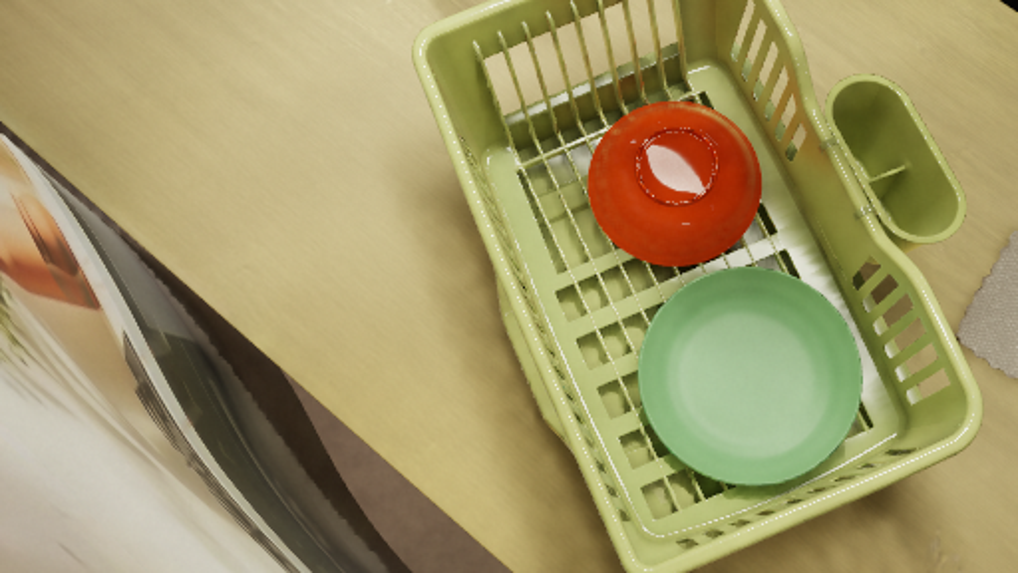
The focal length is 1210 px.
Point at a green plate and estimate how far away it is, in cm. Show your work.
Pixel: (756, 335)
Edges: (670, 296), (828, 455)
Span in pixels = √((828 - 670)² + (455 - 296)²) = 224 px
Physical span ≈ 17.9 cm
Depth = focal length · physical span / span in pixels = 1210 · 17.9 / 224 = 96.7 cm
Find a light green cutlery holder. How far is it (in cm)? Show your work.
Pixel: (871, 122)
Edges: (837, 81), (932, 244)
Span in pixels = √((932 - 837)² + (244 - 81)²) = 189 px
Physical span ≈ 14.8 cm
Depth = focal length · physical span / span in pixels = 1210 · 14.8 / 189 = 94.8 cm
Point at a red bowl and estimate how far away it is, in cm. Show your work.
Pixel: (665, 166)
Edges: (588, 184), (761, 184)
Span in pixels = 761 - 588 = 173 px
Physical span ≈ 14.7 cm
Depth = focal length · physical span / span in pixels = 1210 · 14.7 / 173 = 102.8 cm
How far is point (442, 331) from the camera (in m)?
1.09
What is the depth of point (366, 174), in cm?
113.2
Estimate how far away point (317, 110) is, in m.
1.15
